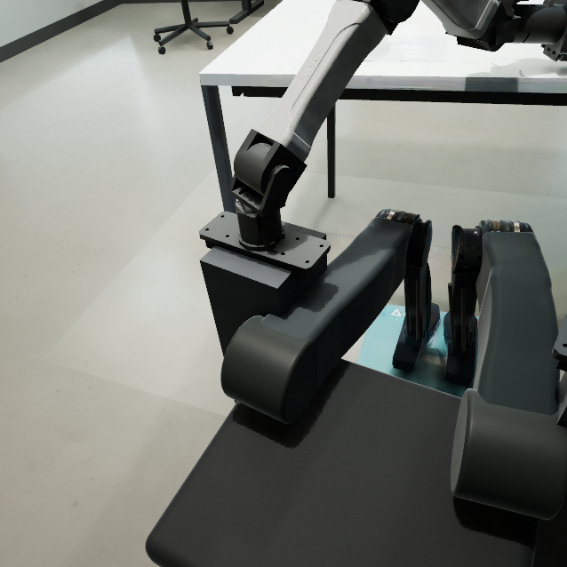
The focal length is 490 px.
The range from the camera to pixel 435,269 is 1.64m.
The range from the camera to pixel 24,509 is 1.12m.
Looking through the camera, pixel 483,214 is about 1.84m away.
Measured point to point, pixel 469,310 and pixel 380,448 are 0.47m apart.
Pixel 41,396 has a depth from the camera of 1.36m.
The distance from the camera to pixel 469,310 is 1.04m.
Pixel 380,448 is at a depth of 0.69m.
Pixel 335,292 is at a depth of 0.76m.
